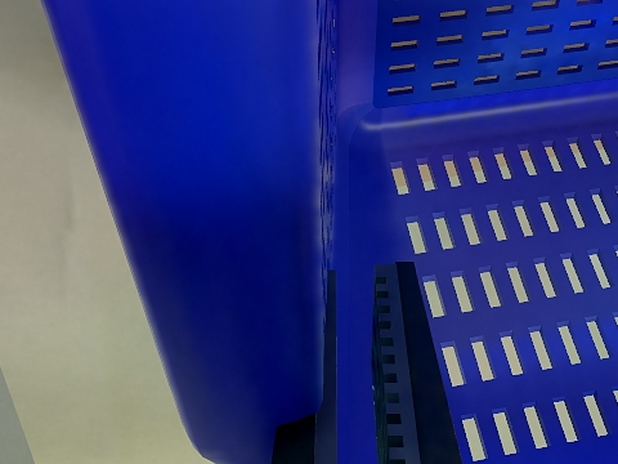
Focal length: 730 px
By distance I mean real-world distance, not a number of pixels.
Q1. Next, the distance between the spot at pixel x=519, y=313 and the spot at pixel x=213, y=416.
A1. 4.1 inches

Q2. Next, the distance between the spot at pixel x=440, y=432 and the spot at pixel x=488, y=236.
A2. 3.8 inches

Q3. Next, the distance between the spot at pixel x=355, y=386 and the spot at pixel x=219, y=240.
A3. 4.1 inches

Q4. Check if the spot at pixel x=124, y=193 is closer to camera than the spot at pixel x=213, y=416.
A4. yep

Q5. What is the distance between the camera and the spot at pixel x=519, y=313?
A5. 7.0 inches

